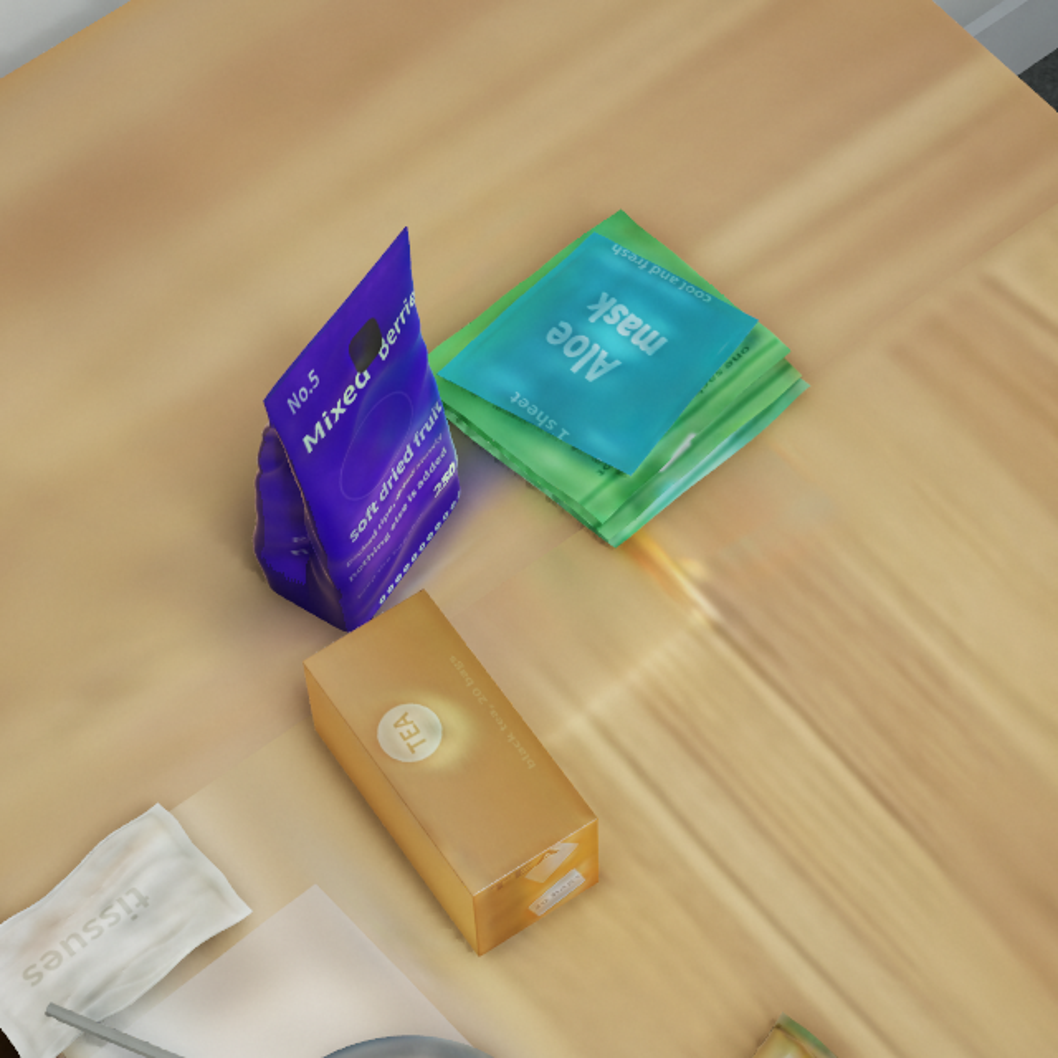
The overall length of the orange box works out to 0.16 m.
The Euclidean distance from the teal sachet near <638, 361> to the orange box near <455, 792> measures 0.28 m.
